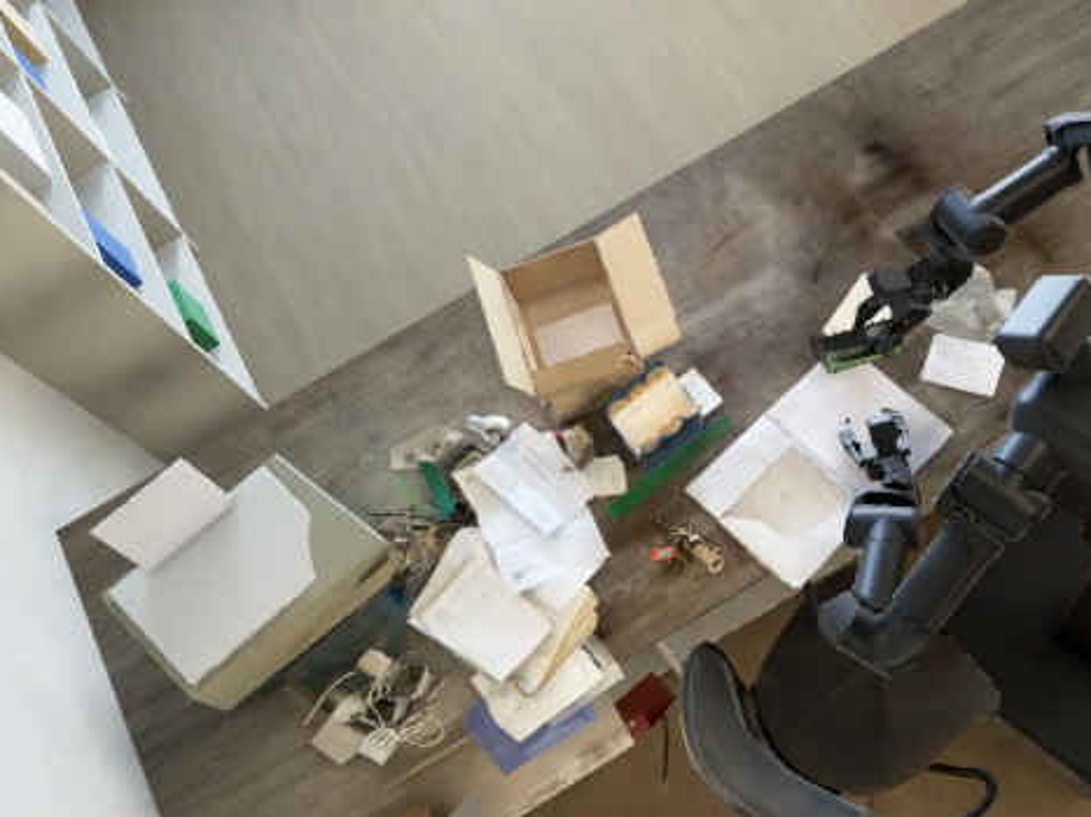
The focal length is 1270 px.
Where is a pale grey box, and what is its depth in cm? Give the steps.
Location: (300, 561)
Opposite edges: (138, 639), (321, 490)
Span in the image = √((321 - 138)² + (639 - 490)²) = 236 px
True span ≈ 44.4 cm
Distance = focal length × true span / span in the image = 1270 × 44.4 / 236 = 238.9 cm
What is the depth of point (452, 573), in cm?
250.2
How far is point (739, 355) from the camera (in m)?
2.617
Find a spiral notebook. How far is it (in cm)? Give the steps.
Location: (482, 640)
Opposite edges: (453, 655), (508, 590)
Span in the image = √((508 - 453)² + (655 - 590)²) = 85 px
True span ≈ 16.1 cm
Distance = focal length × true span / span in the image = 1270 × 16.1 / 85 = 240.6 cm
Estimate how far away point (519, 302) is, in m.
2.739
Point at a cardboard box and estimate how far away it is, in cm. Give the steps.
Location: (636, 309)
Opposite edges: (495, 345), (665, 292)
Span in the image = √((665 - 495)² + (345 - 292)²) = 178 px
True span ≈ 34.8 cm
Distance = focal length × true span / span in the image = 1270 × 34.8 / 178 = 248.3 cm
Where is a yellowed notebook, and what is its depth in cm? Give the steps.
Location: (573, 603)
Opposite edges: (543, 688), (568, 571)
Span in the image = √((568 - 543)² + (688 - 571)²) = 120 px
True span ≈ 22.9 cm
Distance = focal length × true span / span in the image = 1270 × 22.9 / 120 = 242.4 cm
